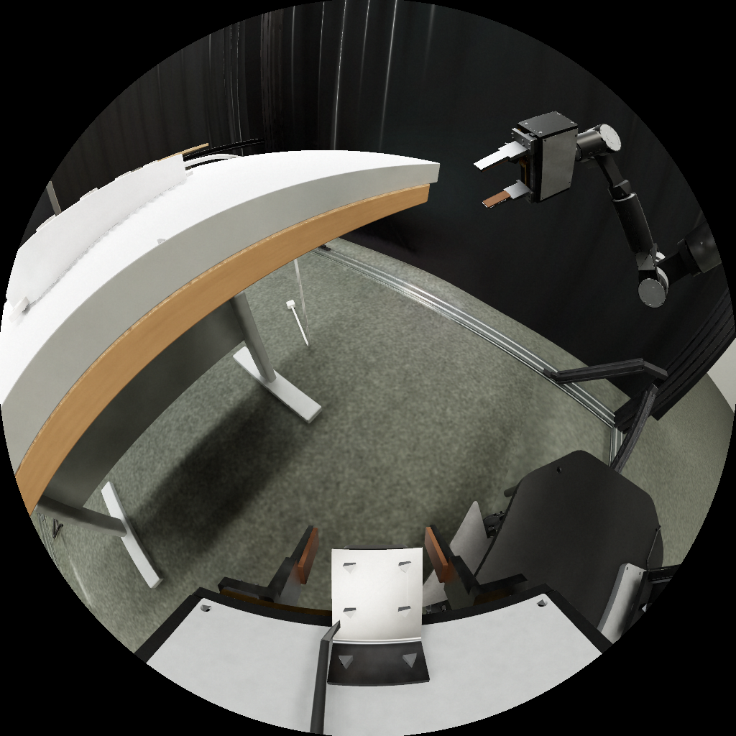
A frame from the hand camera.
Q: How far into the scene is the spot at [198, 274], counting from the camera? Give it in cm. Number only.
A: 6.9
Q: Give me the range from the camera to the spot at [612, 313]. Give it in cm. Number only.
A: 69.4
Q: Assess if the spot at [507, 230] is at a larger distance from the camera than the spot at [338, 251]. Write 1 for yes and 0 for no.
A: 0
